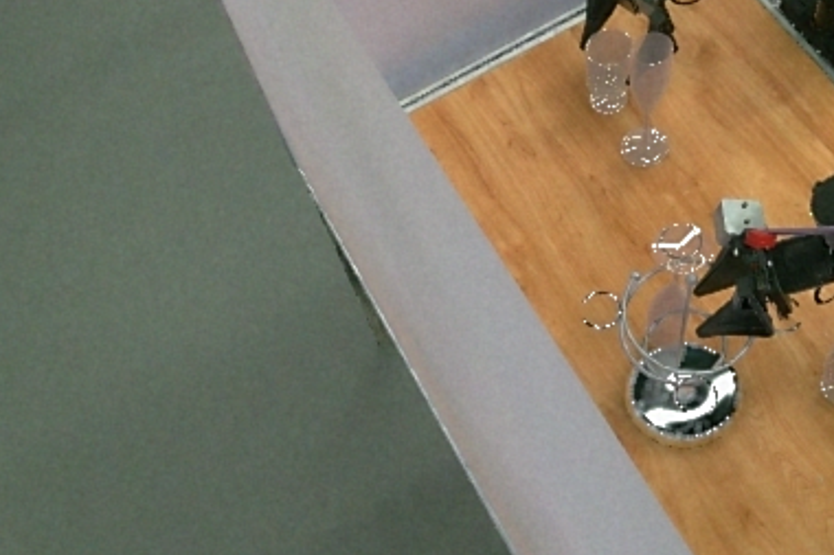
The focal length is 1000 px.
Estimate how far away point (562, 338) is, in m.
1.412
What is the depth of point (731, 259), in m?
1.074
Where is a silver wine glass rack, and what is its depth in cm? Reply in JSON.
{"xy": [666, 406], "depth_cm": 132.1}
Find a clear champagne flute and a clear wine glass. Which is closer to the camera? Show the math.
Clear champagne flute: at (646, 47), depth ≈ 133.5 cm
Clear wine glass: at (611, 99), depth ≈ 152.5 cm
Compare the depths: 133.5 < 152.5
Closer to the camera: clear champagne flute
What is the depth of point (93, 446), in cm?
239.6
